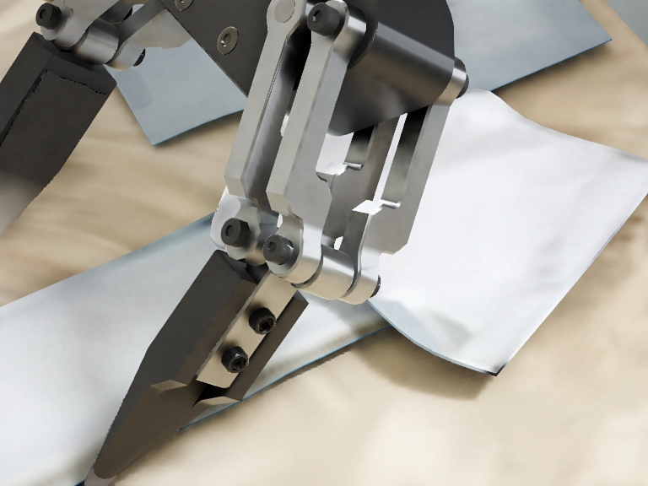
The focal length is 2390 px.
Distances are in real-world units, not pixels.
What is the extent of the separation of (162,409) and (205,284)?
0.100 feet

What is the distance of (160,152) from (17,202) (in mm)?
50

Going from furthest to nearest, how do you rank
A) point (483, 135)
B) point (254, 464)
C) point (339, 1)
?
1. point (483, 135)
2. point (254, 464)
3. point (339, 1)

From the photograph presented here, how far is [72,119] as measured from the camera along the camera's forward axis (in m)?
0.549

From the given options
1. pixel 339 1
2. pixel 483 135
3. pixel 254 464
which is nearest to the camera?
pixel 339 1

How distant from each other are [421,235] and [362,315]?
24 millimetres

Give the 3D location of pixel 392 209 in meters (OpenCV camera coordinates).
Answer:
(0.014, -0.007, 0.481)

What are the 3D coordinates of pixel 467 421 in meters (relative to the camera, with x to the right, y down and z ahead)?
(0.031, 0.038, 0.511)

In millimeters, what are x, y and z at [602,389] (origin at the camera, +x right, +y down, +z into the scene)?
(60, 31, 514)

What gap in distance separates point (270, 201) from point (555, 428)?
0.285ft

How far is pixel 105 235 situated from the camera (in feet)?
1.871

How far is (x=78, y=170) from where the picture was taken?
59.0 cm

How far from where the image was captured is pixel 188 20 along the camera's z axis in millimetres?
504

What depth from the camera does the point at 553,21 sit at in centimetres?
60.8

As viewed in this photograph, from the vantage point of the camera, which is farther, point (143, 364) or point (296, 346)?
point (296, 346)

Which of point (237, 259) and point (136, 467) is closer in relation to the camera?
point (237, 259)

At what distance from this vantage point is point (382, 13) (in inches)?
18.34

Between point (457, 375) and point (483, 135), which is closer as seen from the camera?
point (457, 375)

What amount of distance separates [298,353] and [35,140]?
0.079m

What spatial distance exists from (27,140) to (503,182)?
110 millimetres

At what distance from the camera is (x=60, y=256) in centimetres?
56.6

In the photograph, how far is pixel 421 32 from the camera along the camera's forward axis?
1.554ft

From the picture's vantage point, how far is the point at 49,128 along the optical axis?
547 mm
